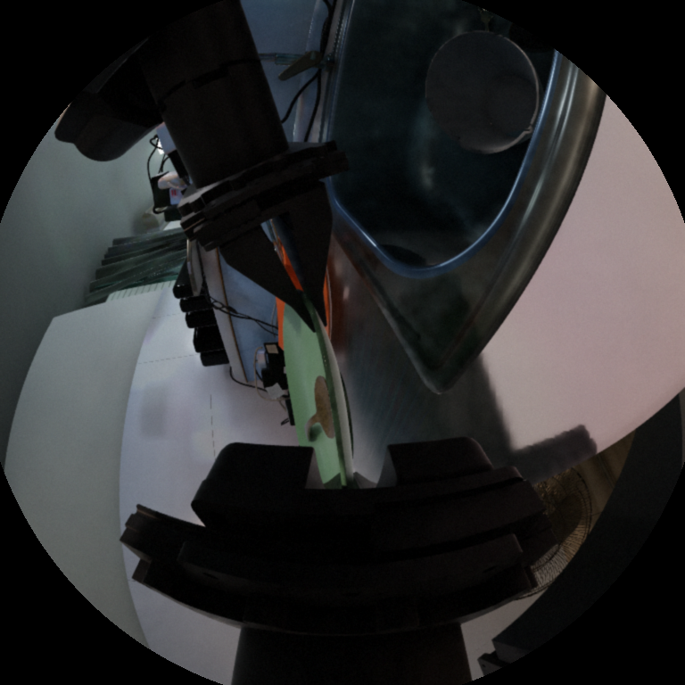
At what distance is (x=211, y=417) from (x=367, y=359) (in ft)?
2.607

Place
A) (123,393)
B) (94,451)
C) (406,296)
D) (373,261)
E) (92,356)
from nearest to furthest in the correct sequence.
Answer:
(406,296)
(373,261)
(94,451)
(123,393)
(92,356)

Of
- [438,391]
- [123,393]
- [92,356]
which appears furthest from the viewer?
[92,356]

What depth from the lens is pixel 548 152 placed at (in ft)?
0.189

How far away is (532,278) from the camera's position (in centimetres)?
8.9

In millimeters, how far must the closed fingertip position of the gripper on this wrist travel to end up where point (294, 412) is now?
179

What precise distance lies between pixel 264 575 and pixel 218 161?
0.135m

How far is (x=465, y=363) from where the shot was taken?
0.452 feet

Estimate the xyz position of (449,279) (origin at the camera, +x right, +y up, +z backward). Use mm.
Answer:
(67, 39, -143)

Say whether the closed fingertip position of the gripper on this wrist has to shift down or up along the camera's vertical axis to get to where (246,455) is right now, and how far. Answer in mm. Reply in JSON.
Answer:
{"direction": "up", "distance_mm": 63}

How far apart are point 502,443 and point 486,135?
34.8 centimetres

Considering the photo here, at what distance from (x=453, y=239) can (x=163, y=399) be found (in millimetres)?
1090

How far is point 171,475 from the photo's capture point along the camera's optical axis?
2.102ft

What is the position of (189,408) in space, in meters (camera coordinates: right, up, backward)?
(-0.597, -0.256, -0.827)

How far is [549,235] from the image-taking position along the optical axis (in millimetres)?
72

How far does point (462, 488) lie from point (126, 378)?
1.306m

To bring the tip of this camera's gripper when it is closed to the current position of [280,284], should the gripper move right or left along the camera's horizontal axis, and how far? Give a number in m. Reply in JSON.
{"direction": "left", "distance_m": 0.034}

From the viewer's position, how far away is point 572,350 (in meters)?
0.074

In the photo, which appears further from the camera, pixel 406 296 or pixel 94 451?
pixel 94 451

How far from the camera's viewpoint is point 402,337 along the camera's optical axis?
20.1 cm

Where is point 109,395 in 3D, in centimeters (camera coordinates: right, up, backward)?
(-105.5, -24.0, -76.2)

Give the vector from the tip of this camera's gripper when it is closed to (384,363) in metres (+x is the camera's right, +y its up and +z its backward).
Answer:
(0.039, 0.064, -0.105)

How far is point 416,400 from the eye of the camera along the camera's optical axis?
0.200 m

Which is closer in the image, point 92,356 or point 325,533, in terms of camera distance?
point 325,533

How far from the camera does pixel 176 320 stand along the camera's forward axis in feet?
3.627

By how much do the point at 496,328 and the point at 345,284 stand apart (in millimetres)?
230

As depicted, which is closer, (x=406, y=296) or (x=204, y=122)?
(x=204, y=122)
